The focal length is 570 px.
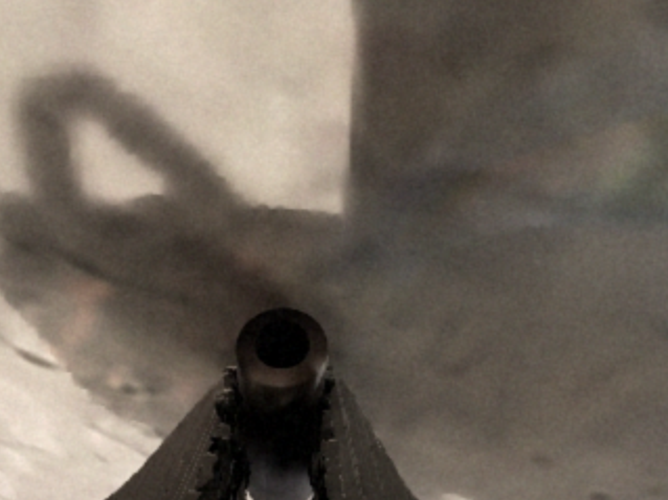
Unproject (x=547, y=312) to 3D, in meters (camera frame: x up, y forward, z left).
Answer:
(-0.008, 0.082, -0.029)

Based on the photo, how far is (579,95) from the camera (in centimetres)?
5.8

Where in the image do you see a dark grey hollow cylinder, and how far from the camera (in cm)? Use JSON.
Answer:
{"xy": [266, 348], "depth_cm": 9.0}

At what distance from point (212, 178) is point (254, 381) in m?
0.028

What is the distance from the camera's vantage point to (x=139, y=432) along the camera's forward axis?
133mm

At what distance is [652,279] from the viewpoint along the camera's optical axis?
74 millimetres

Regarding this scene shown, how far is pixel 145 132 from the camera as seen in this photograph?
71 millimetres

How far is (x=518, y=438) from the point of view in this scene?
0.346 feet

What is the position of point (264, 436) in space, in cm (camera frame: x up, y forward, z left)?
(-2.7, 9.0, 1.1)

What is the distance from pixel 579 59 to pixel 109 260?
7.3 cm

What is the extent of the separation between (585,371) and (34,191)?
8.6 cm

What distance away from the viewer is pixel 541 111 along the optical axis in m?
0.060

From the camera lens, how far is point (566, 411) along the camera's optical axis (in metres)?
0.097

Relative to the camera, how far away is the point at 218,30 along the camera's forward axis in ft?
0.193

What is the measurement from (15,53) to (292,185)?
0.038 meters
